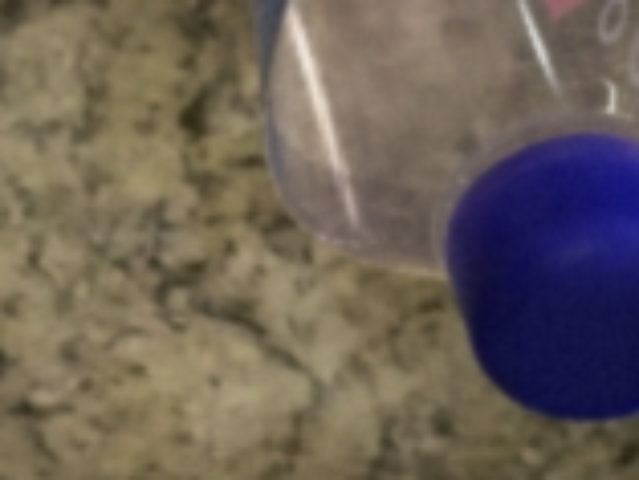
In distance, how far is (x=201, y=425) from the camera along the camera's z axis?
44.6 centimetres

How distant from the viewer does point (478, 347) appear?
8.17 inches

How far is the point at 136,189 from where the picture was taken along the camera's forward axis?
403mm

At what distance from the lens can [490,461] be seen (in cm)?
46.2

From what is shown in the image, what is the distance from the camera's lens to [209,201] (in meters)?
0.407

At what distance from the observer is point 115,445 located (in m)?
0.448

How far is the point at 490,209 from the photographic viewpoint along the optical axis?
20.9 cm

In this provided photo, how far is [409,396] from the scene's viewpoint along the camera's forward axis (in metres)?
0.447
